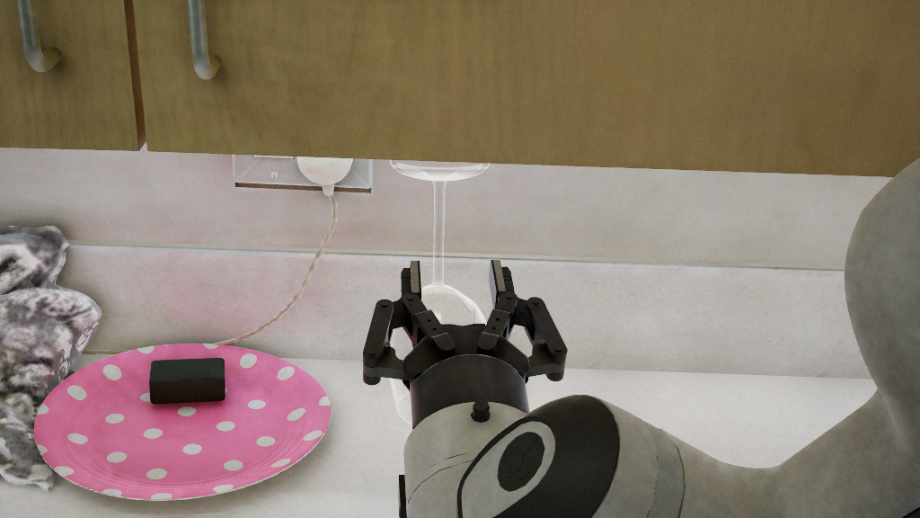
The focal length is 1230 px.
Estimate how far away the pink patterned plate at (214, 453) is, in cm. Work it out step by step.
True size ≈ 22.5 cm
Edge pixels: (34, 430), (330, 412)
Size in the image = √((330 - 34)² + (430 - 412)²) = 297 px
Depth = focal length · true size / size in the image = 1230 · 22.5 / 297 = 93.2 cm
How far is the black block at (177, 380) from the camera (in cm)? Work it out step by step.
True size ≈ 6.0 cm
Edge pixels: (149, 382), (225, 379)
Size in the image = √((225 - 149)² + (382 - 379)²) = 76 px
Depth = focal length · true size / size in the image = 1230 · 6.0 / 76 = 97.1 cm
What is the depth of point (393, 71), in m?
0.605
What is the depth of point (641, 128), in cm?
61.4
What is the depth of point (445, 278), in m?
1.041
